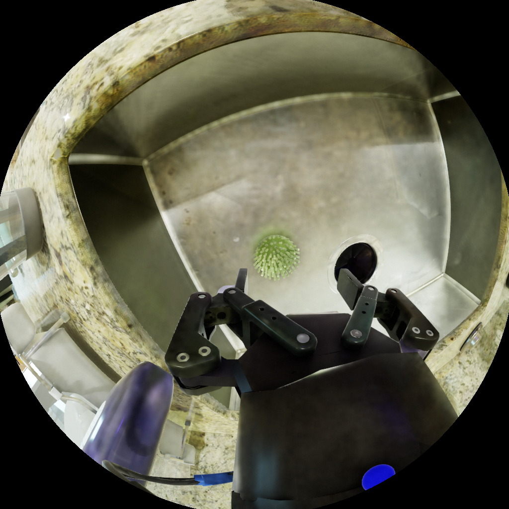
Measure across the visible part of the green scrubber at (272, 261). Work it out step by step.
Actual size ≈ 5.9 cm
Edge pixels: (261, 275), (290, 241)
Size in the image = √((290 - 261)² + (275 - 241)²) = 45 px
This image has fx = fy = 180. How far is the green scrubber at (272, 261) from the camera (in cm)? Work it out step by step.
Depth = focal length · actual size / size in the image = 180 · 5.9 / 45 = 23.6 cm
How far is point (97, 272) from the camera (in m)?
0.11
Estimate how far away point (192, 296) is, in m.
0.10
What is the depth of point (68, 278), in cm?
10.4
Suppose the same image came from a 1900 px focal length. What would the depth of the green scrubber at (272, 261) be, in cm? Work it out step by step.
Depth = focal length · actual size / size in the image = 1900 · 5.9 / 45 = 249.1 cm
